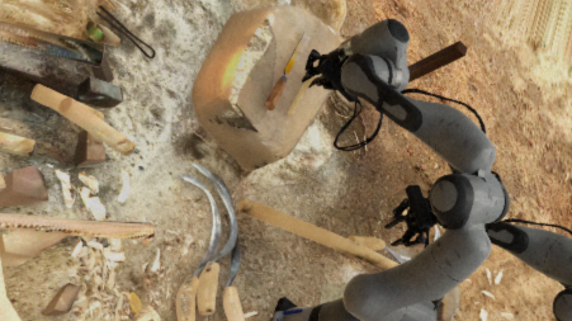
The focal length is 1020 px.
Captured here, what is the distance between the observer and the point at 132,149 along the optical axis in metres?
2.369

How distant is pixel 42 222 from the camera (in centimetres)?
212.1

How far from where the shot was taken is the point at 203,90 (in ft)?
8.588

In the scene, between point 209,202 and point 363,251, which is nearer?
point 209,202

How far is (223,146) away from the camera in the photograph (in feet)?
8.741

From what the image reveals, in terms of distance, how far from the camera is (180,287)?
2.463m

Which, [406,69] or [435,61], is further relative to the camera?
[435,61]

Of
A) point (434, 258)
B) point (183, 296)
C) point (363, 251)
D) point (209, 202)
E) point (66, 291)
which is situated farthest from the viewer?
point (363, 251)

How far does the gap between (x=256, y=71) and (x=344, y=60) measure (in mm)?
235

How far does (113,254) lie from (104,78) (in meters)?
0.422

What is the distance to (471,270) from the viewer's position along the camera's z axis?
225.3 centimetres

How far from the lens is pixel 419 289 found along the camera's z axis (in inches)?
90.15

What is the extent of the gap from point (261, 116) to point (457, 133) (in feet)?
1.766

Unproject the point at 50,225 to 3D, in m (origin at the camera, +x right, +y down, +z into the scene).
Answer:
(-0.490, 0.134, 2.131)

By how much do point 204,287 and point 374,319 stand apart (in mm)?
426

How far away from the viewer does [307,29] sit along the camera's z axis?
2796mm

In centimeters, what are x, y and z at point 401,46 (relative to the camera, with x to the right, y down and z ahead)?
(27.5, -27.2, 243.3)

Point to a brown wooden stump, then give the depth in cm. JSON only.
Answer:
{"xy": [239, 131], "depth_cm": 259.1}
